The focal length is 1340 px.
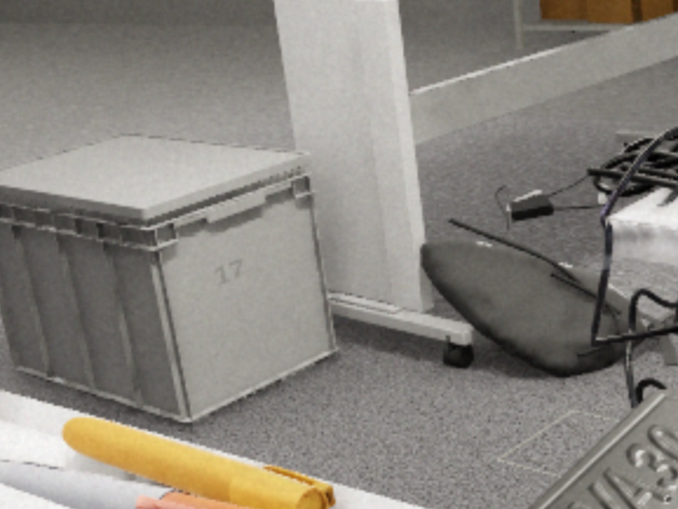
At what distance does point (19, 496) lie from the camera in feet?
1.485

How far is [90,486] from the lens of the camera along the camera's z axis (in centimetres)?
47.3

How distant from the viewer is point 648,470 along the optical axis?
37.8 centimetres

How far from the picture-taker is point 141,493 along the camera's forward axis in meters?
0.460

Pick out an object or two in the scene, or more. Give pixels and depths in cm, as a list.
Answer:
- orange marker (153, 460): 49.9 cm

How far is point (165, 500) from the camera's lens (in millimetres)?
454

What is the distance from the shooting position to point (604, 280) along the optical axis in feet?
2.691
